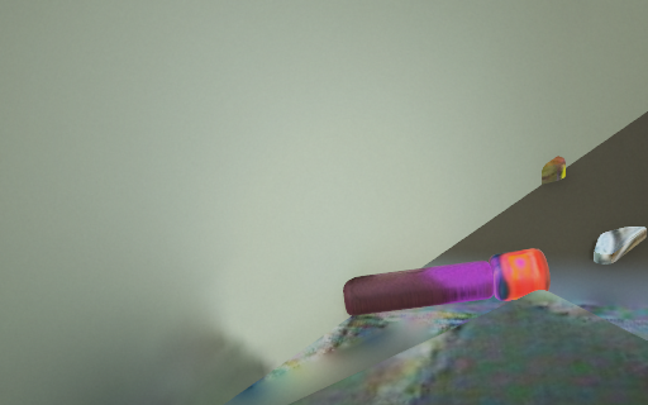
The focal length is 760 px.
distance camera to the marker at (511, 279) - 0.32 metres
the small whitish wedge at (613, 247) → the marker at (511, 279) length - 0.06 metres
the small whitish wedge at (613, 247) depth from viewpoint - 0.34 metres
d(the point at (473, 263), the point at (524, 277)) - 0.02 metres
